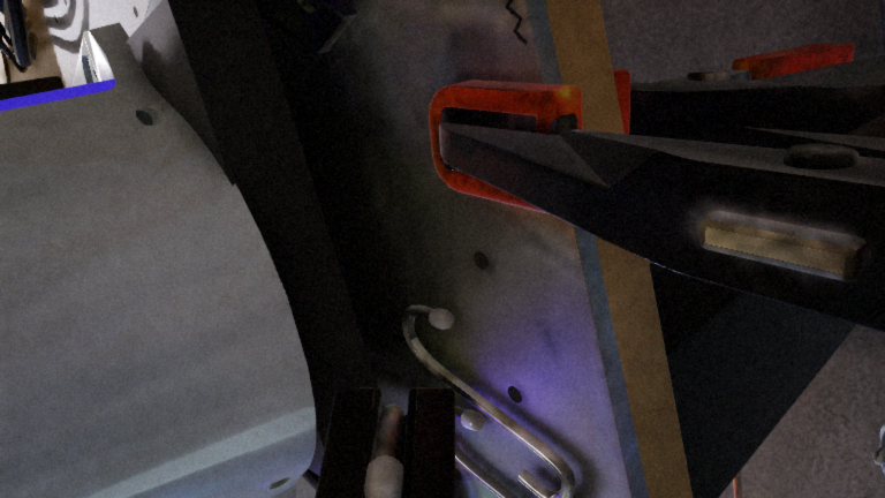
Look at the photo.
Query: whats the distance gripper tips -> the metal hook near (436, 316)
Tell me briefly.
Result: Estimated at 0.073 meters.
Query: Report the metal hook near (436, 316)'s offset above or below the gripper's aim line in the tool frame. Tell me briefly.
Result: It's 0.026 meters down in the gripper's frame.
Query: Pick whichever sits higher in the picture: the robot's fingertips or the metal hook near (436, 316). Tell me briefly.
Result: The metal hook near (436, 316) is higher in the picture.
